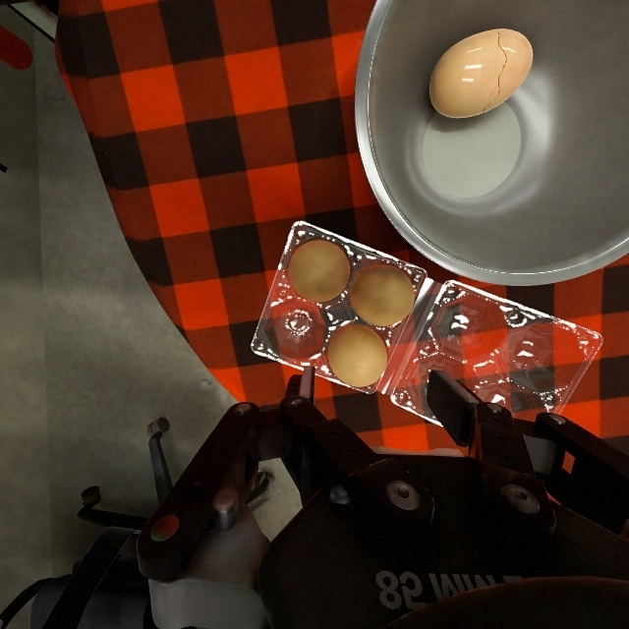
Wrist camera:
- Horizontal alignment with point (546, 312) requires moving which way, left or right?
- Right
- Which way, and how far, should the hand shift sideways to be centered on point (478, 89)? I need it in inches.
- Right by 2.8 in
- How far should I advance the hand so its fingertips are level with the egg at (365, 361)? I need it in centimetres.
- About 2.1 cm
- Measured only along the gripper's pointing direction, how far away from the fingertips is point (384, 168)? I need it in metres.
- About 0.051 m
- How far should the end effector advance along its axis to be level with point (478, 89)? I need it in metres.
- About 0.050 m
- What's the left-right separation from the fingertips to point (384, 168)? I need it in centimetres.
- Right by 1.5 cm
